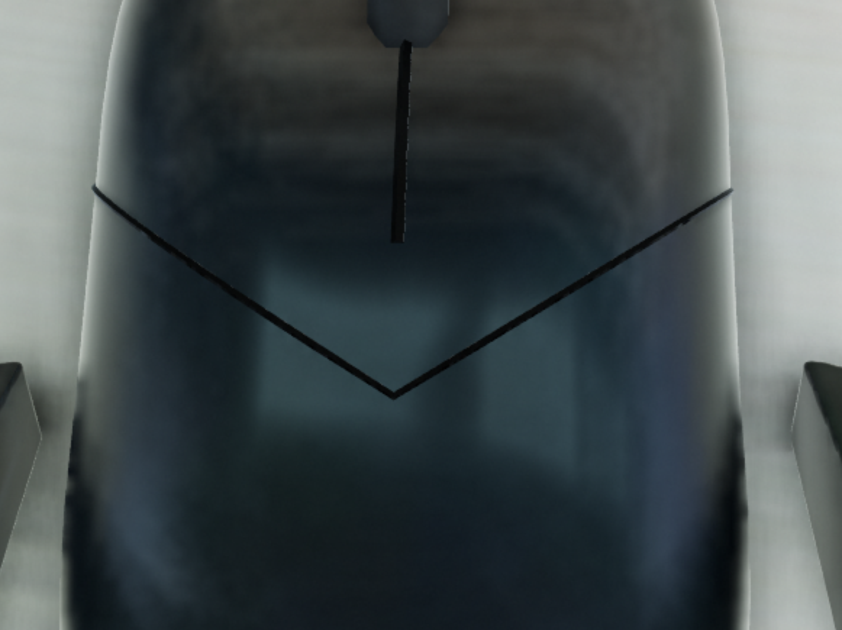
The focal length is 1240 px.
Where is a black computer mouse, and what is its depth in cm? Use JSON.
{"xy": [290, 417], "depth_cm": 8.0}
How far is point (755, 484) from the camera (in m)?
0.111
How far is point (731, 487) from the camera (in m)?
0.088
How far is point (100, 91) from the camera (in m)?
0.117
